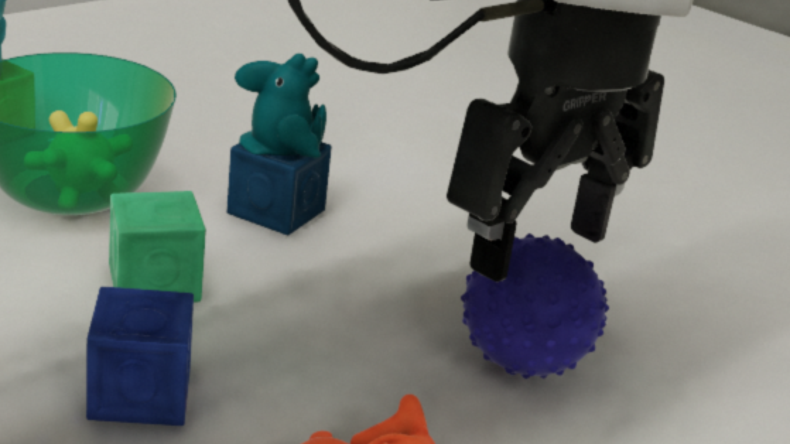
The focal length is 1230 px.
> Quick one: depth of the dark blue block at x=290, y=207? (in cm) Digits only.
87
> Let's figure out how wide the blue block at x=160, y=340 is. (in cm) Digits only.
6
> Is the teal toy bird or is the blue block at x=160, y=340 the farther one from the camera?
teal toy bird
